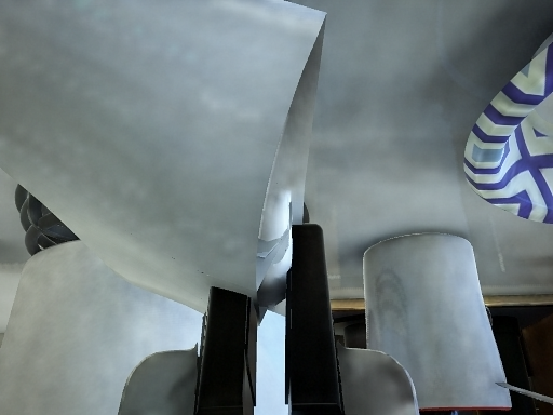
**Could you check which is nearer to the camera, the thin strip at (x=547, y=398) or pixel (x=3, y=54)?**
Pixel (x=3, y=54).

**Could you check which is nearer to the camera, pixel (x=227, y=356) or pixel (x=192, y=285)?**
Pixel (x=227, y=356).

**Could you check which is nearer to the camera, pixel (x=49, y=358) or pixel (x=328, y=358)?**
Pixel (x=328, y=358).

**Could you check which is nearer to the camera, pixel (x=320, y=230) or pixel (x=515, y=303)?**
Pixel (x=320, y=230).

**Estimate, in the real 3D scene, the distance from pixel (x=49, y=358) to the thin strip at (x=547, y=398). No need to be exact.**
22 centimetres.

